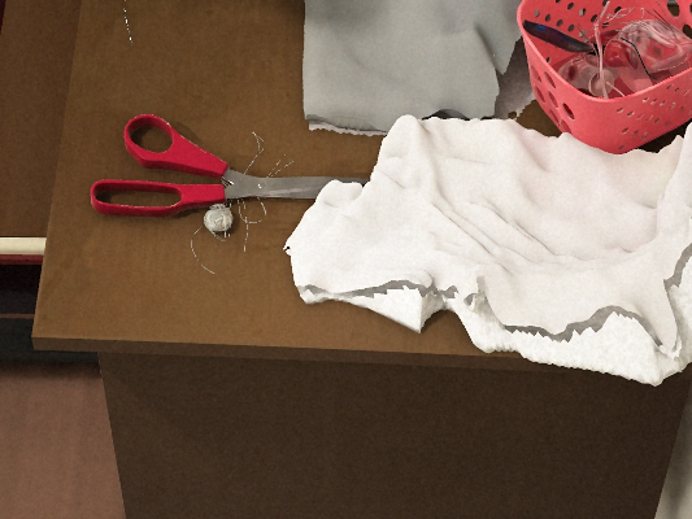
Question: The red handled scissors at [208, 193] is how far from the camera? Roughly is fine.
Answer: The depth is 1.5 m.

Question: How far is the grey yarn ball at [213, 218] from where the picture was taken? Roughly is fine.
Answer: It's about 1.5 m away.

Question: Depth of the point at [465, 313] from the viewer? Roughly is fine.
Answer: Around 1.4 m.

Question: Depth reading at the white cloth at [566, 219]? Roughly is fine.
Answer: 1.4 m from the camera.

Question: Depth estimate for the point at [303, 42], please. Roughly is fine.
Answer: Looks like 1.6 m.

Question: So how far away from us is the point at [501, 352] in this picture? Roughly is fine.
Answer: Somewhere near 1.4 m.

